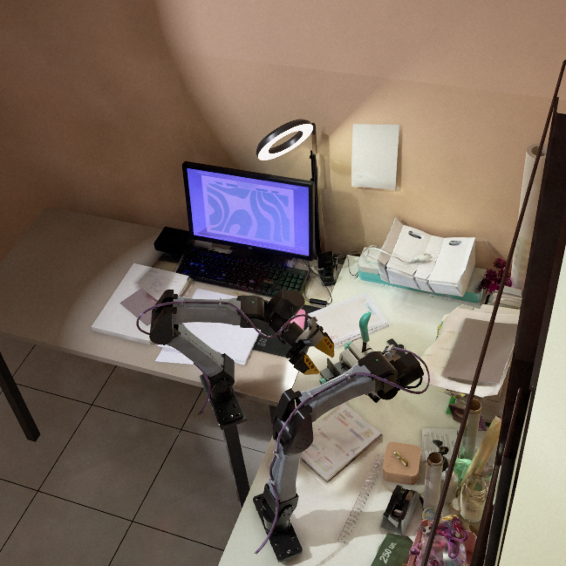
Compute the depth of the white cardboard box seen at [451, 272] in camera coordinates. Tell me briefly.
The white cardboard box seen at [451, 272] sits about 2.69m away.
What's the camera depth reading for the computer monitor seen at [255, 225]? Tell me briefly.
I'd say 2.87m.
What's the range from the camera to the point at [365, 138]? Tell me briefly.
Looks like 2.64m.
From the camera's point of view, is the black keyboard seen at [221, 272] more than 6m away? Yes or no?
no
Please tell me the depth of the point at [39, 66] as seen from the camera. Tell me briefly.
Looks like 2.92m.
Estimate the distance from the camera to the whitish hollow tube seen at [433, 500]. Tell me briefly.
Around 2.22m.
